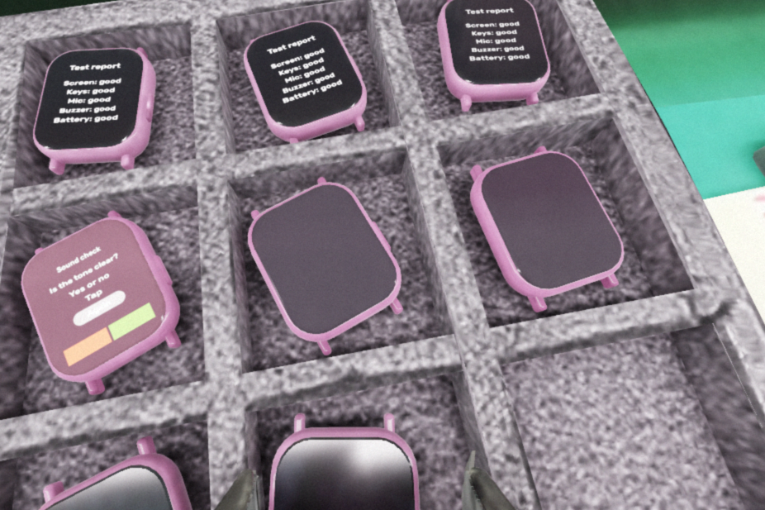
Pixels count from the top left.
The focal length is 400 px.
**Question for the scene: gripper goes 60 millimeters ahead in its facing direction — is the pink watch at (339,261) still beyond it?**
No

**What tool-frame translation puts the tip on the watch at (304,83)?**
21 millimeters left, 86 millimeters up and 86 millimeters forward

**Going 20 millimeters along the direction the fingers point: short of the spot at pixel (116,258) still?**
Yes

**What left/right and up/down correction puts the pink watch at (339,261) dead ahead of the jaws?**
7 millimeters left and 37 millimeters up

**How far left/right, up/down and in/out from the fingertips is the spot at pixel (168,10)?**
75 millimeters left, 111 millimeters up and 108 millimeters forward

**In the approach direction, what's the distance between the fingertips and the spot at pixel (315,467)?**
Around 7 millimeters

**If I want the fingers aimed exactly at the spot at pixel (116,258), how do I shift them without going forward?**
75 millimeters left and 36 millimeters up

